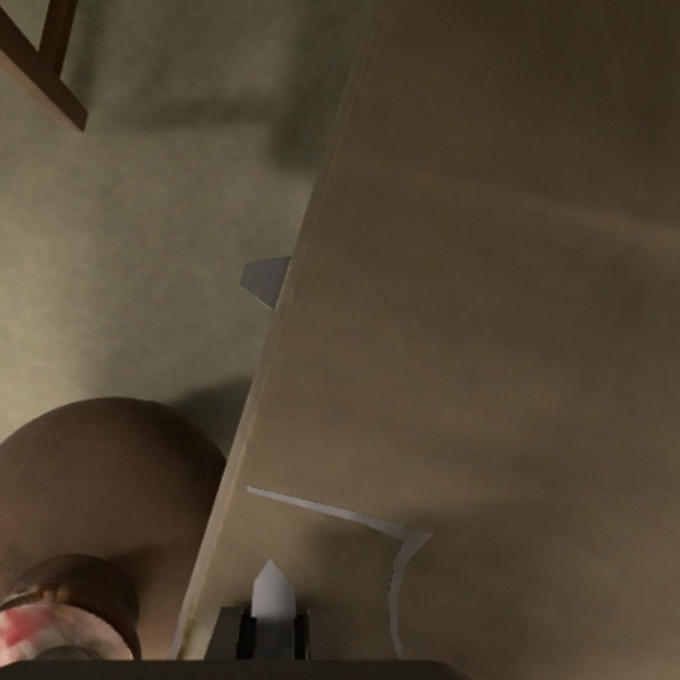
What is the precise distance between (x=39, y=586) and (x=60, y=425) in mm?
185

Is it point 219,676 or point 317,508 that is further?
point 317,508

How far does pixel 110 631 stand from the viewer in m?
0.39

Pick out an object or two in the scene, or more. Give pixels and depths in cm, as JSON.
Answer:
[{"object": "thin angular offcut", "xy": [412, 544], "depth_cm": 10.8}]

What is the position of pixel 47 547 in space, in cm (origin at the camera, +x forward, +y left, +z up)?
(45.8, 26.7, -18.8)

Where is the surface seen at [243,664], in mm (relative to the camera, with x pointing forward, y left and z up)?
(23, 4, -14)

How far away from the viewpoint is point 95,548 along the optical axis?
467 millimetres

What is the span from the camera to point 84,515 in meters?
0.47

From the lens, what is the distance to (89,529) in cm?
47.0

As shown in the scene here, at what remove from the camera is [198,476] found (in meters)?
0.56

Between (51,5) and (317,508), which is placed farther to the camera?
(51,5)

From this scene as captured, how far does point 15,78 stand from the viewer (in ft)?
1.85

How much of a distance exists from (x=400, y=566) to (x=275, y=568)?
26 millimetres

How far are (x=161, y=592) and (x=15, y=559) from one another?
0.14m

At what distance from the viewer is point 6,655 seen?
37.7 centimetres

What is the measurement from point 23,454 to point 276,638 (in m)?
0.52

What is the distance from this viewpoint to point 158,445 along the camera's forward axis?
21.54 inches
